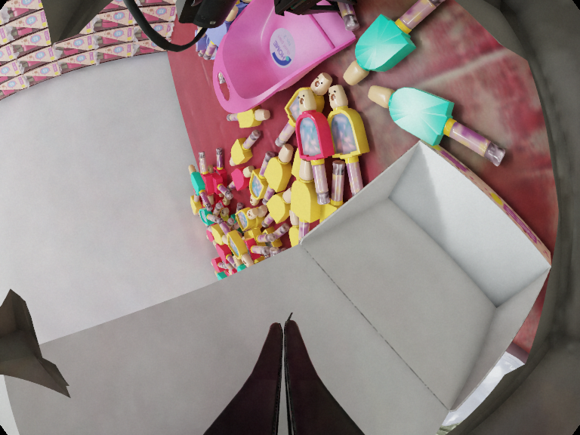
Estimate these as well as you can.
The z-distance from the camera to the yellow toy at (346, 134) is 34.8 centimetres.
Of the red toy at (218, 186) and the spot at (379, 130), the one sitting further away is the red toy at (218, 186).
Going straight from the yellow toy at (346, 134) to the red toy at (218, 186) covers 52.8 centimetres.
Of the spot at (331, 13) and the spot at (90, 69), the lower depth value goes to the spot at (331, 13).
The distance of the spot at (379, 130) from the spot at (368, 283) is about 22.4 centimetres.
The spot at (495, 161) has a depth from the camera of 19.2 centimetres.
